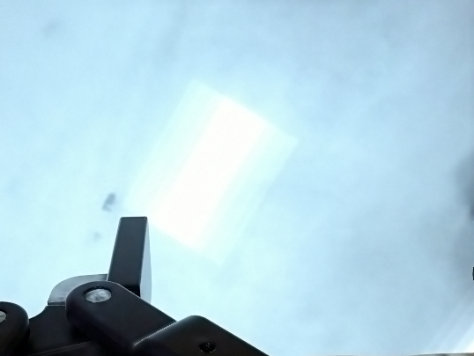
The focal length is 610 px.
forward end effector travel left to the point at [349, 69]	8.8 cm
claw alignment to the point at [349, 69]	3.1 cm right, 2.8 cm up
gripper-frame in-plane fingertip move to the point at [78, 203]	8.1 cm left, 3.2 cm down
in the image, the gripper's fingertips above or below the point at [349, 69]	below
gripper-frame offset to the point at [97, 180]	7.3 cm left, 2.1 cm down, 9.2 cm forward
